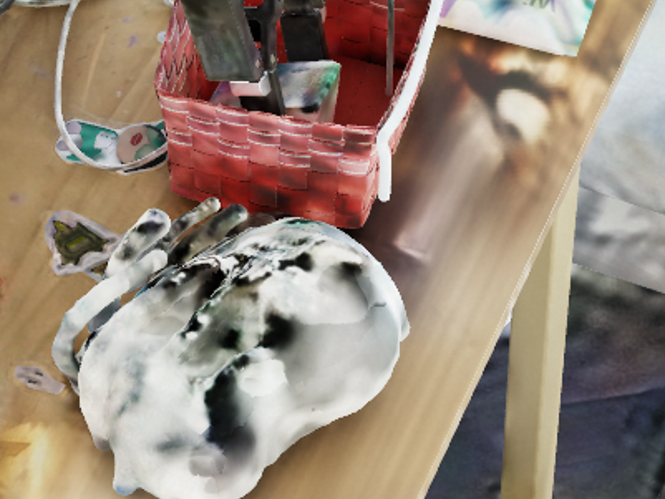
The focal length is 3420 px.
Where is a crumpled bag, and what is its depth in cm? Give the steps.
Position in the image: (188, 428)
Opposite edges: (91, 430), (350, 237)
Size in pixels = sqrt((350 - 91)^2 + (430 - 237)^2) = 323 px
Real size: about 16.0 cm
Depth = focal length * real size / size in pixels = 3420 * 16.0 / 323 = 169.4 cm
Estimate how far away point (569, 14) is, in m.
1.888
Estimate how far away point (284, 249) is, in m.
1.690
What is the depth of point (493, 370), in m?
2.418
